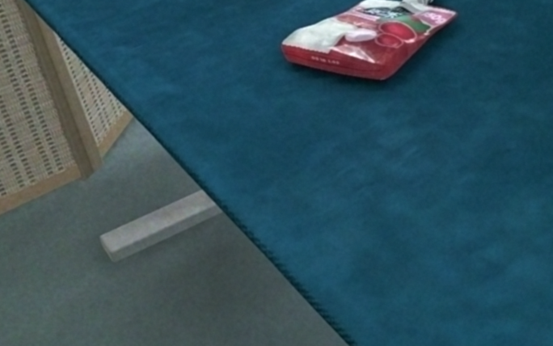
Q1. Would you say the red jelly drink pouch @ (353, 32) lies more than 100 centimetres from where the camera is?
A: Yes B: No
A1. B: No

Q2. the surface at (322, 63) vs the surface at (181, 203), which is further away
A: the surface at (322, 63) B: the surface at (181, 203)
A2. B: the surface at (181, 203)

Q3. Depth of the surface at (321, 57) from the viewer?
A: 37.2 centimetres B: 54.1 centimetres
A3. B: 54.1 centimetres

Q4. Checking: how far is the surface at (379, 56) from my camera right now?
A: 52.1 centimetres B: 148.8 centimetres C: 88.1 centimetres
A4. A: 52.1 centimetres

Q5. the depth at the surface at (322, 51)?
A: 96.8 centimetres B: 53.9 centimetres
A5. B: 53.9 centimetres

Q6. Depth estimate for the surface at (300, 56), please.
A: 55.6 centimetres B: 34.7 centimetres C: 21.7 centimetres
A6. A: 55.6 centimetres

